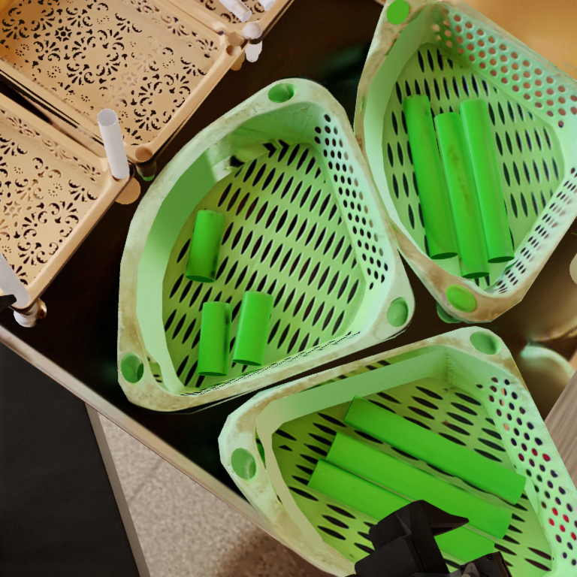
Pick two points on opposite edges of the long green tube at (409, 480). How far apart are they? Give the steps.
True size ≈ 19.2 cm
Endpoints: (331, 444), (508, 526)
Size in pixels = √((508 - 331)² + (526 - 444)²) = 195 px
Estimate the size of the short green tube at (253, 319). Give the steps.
True size ≈ 7.8 cm
Endpoints: (246, 364), (258, 291)
Size in pixels = √((258 - 246)² + (364 - 291)²) = 74 px
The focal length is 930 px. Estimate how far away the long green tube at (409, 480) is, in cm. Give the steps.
Distance from the camera = focal length · true size / size in pixels = 930 · 19.2 / 195 = 91.6 cm
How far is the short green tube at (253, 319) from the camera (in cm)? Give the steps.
Distance from the camera = focal length · true size / size in pixels = 930 · 7.8 / 74 = 98.0 cm
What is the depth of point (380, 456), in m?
0.937
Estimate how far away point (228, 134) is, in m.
0.993
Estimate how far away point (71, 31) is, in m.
1.079
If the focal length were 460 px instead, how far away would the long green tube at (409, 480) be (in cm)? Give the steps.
Distance from the camera = focal length · true size / size in pixels = 460 · 19.2 / 195 = 45.3 cm
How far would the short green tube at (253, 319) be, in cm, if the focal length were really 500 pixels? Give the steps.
Distance from the camera = focal length · true size / size in pixels = 500 · 7.8 / 74 = 52.7 cm
